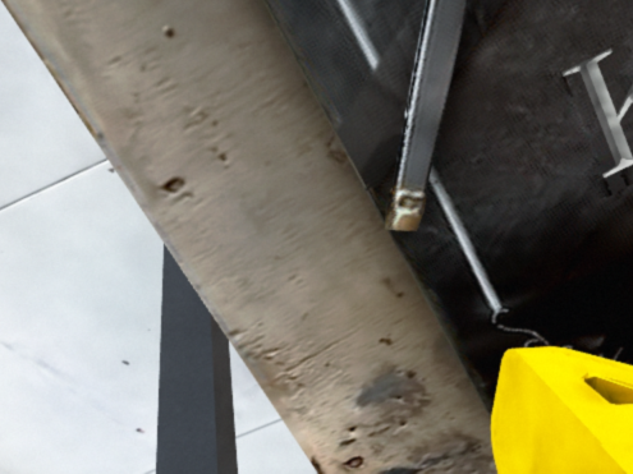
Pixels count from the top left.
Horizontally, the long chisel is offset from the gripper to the right.
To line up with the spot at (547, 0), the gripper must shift right.
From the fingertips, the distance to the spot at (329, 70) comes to 14.0 centimetres.
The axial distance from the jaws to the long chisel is 12.9 centimetres.
